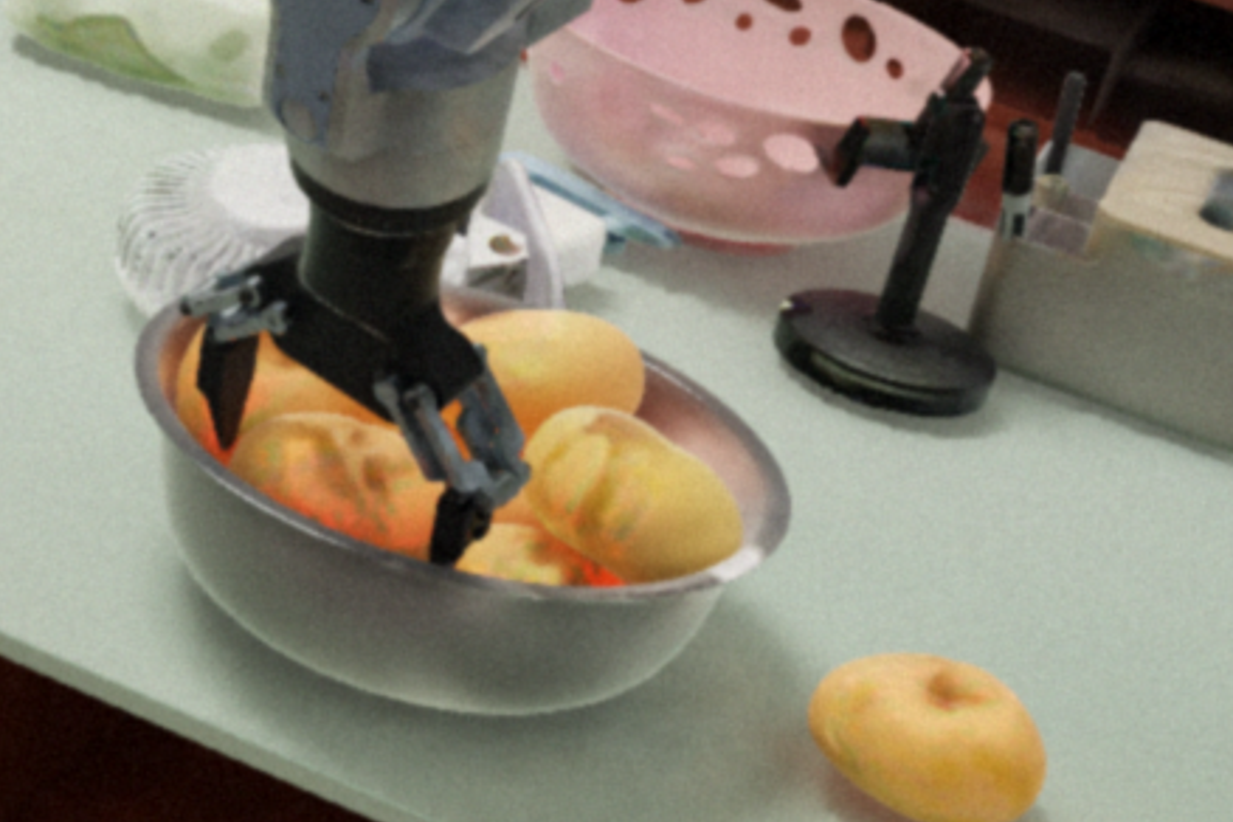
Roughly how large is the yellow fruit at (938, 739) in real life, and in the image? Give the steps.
Physical size ≈ 9.0 cm
Edge pixels: (833, 669), (1032, 803)
Apparent size = sqrt((1032 - 833)^2 + (803 - 669)^2) = 240 px
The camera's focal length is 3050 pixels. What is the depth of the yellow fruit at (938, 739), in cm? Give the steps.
Depth = focal length * physical size / apparent size = 3050 * 9.0 / 240 = 114.4 cm
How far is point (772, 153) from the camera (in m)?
1.760
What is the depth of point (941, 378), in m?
1.522
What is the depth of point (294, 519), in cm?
110.7
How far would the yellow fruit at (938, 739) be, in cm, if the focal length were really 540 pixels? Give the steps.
Depth = focal length * physical size / apparent size = 540 * 9.0 / 240 = 20.2 cm
